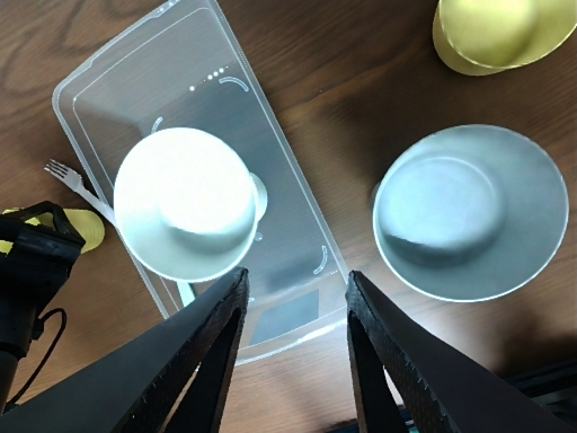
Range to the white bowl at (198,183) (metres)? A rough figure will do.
about 0.23 m
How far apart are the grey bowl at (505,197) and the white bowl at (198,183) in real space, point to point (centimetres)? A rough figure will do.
about 26 cm
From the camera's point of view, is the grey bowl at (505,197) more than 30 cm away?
no
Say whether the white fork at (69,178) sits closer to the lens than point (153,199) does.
no
